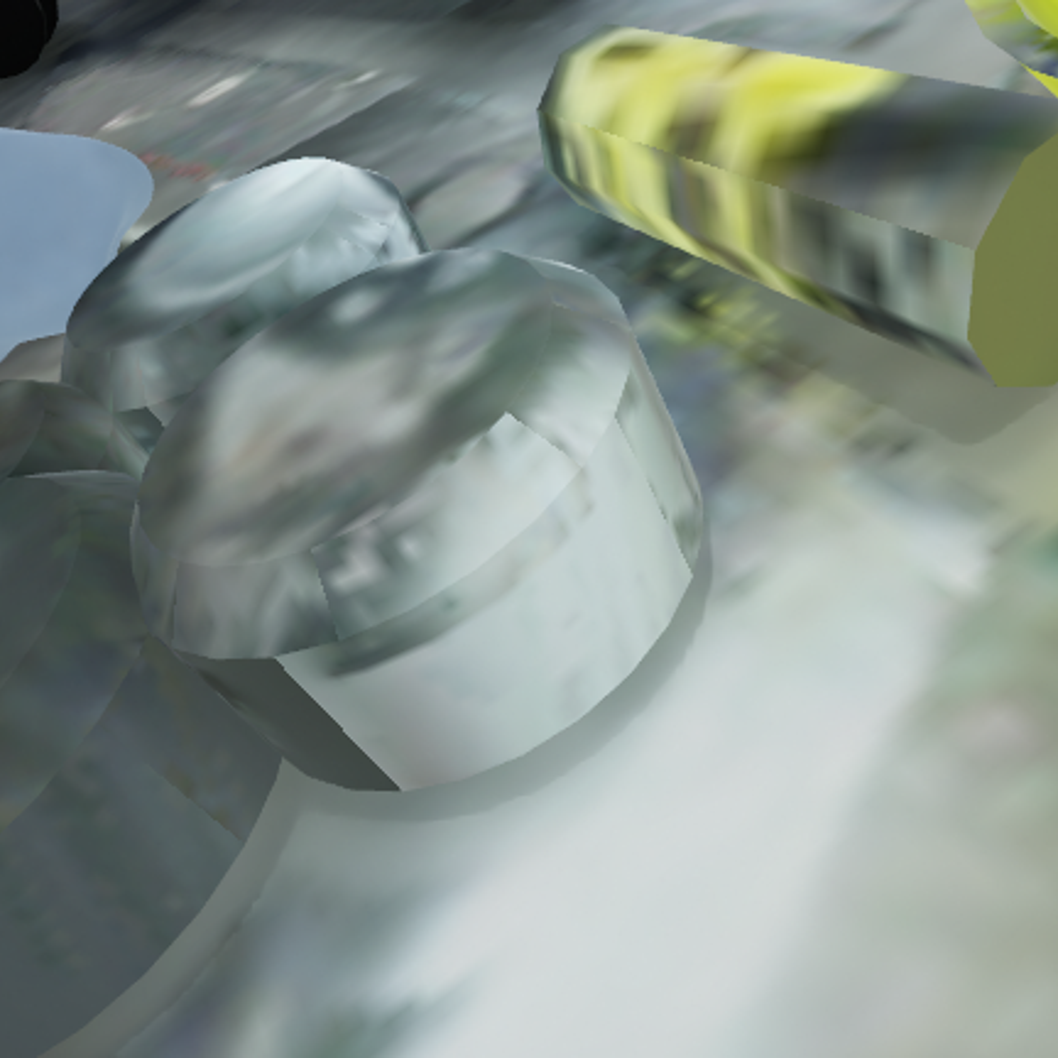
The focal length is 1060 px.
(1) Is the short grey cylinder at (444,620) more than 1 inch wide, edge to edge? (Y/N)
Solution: Y
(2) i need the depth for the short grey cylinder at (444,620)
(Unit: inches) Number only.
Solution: 3
